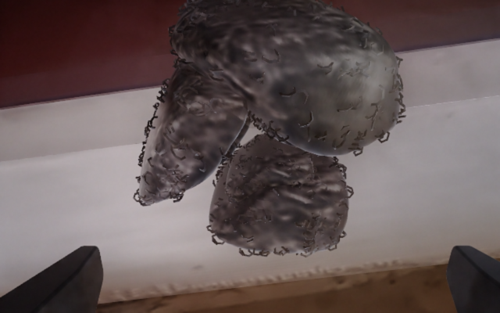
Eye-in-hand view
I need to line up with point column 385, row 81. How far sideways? From here, 32 millimeters right.
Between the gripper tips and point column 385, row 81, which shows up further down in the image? In the image, the gripper tips appear further down.
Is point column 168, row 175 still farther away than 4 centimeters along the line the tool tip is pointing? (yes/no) No
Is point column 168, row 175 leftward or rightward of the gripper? Looks like left.
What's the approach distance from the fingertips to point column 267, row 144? Around 56 millimeters to go.
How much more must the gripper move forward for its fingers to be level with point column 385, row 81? About 41 millimeters.
